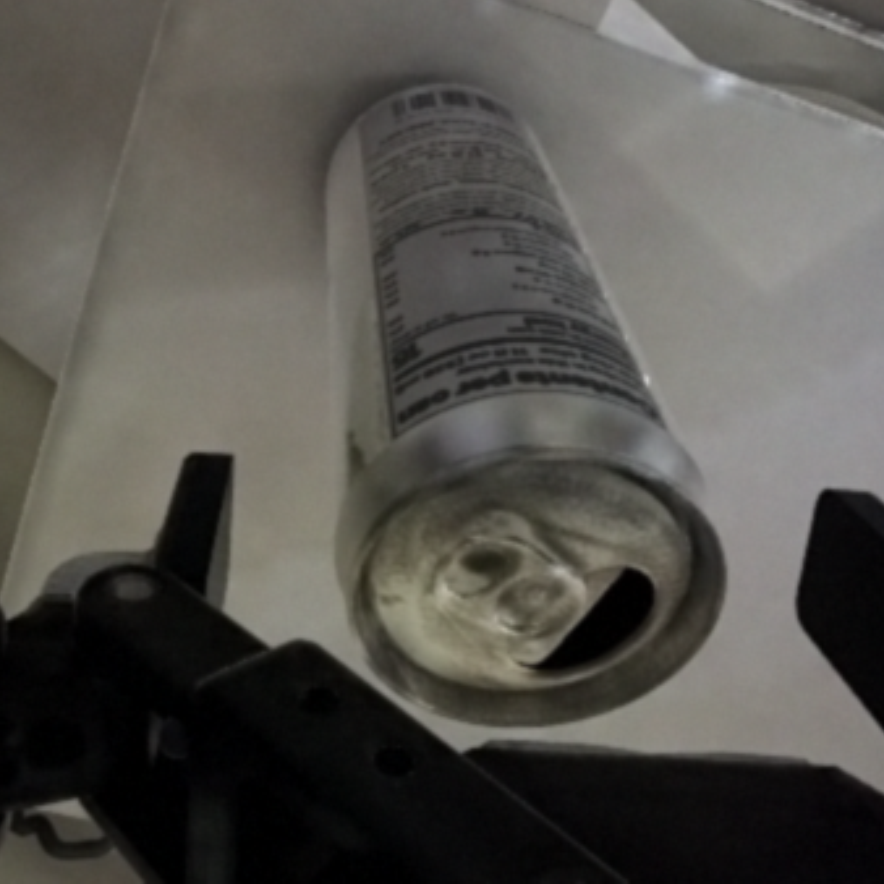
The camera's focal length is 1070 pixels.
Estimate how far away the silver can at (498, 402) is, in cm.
16.8
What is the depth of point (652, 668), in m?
0.164
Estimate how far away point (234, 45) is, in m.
0.267
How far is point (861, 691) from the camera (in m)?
0.141
